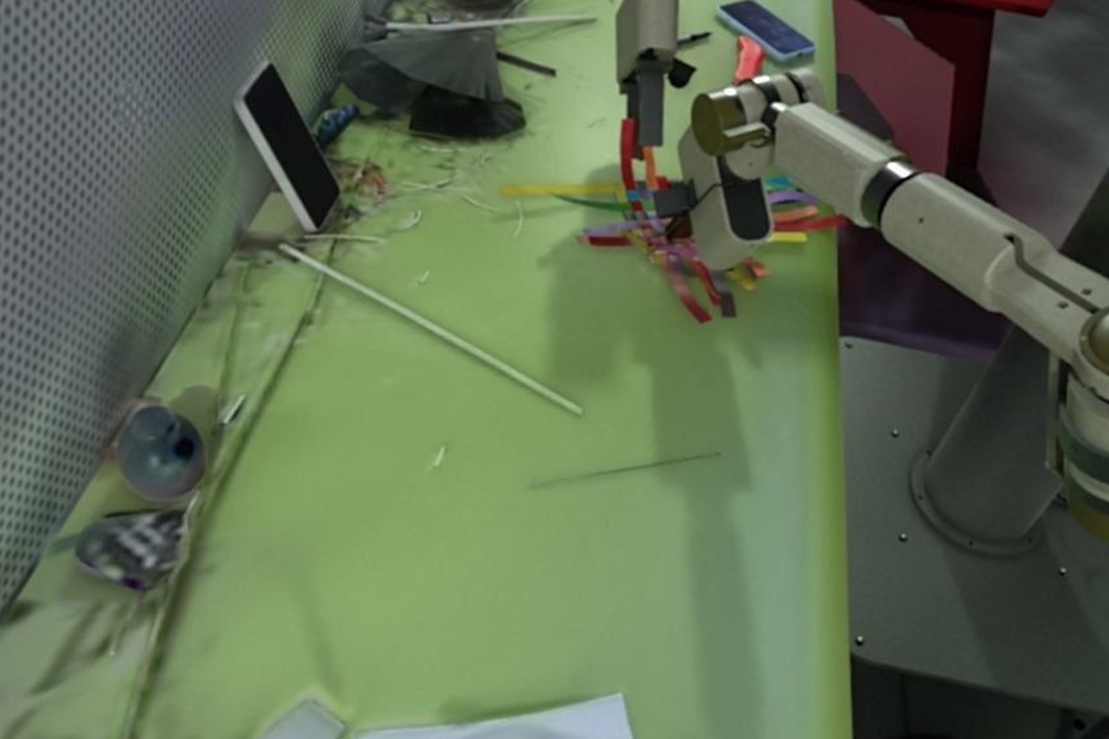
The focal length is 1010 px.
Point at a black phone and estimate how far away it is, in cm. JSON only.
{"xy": [259, 90], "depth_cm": 97.6}
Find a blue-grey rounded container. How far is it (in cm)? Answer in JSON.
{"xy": [179, 462], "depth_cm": 79.0}
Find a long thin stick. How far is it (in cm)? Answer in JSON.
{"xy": [361, 287], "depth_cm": 99.8}
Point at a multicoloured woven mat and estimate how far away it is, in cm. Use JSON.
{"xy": [639, 199], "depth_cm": 115.6}
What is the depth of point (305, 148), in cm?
104.1
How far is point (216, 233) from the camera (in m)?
0.971
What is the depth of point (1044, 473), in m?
1.267
